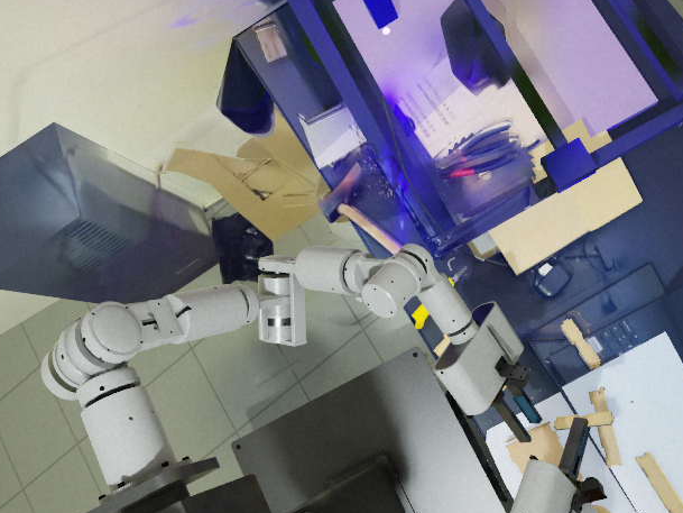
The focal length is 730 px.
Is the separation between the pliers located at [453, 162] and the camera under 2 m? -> Yes
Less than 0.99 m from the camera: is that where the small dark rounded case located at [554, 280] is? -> No
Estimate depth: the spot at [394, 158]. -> I'd estimate 1.35 m.
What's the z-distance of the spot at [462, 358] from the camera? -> Approximately 1.04 m.
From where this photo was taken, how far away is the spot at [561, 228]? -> Depth: 1.31 m.
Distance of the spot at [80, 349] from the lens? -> 0.95 m from the camera.
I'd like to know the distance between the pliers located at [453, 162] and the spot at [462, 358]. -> 0.45 m
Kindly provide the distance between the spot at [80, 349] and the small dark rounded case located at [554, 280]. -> Straight line: 0.81 m.
